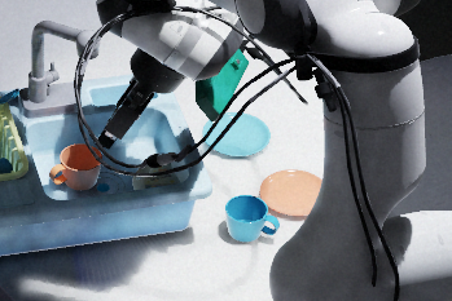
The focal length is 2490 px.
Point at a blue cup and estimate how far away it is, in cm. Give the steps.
Position in the image: (238, 217)
Endpoints: (244, 195), (257, 238)
Size in pixels = √((257 - 244)² + (238 - 195)²) = 45 px
Real size ≈ 6.4 cm
Distance = focal length × real size / size in pixels = 2490 × 6.4 / 45 = 354.1 cm
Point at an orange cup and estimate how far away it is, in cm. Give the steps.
Position in the image: (86, 169)
Endpoints: (59, 157), (96, 179)
Size in pixels = √((96 - 59)² + (179 - 157)²) = 43 px
Real size ≈ 6.0 cm
Distance = focal length × real size / size in pixels = 2490 × 6.0 / 43 = 347.4 cm
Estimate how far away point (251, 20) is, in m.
2.719
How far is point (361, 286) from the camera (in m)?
2.747
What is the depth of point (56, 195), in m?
3.414
